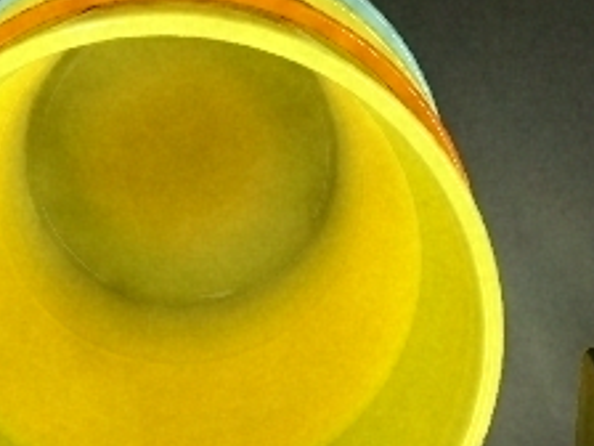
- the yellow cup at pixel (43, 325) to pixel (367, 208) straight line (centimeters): 5
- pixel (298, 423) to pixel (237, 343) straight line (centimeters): 3
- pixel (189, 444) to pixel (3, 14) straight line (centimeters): 7
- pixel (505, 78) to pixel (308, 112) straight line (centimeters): 8
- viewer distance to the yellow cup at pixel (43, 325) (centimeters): 25
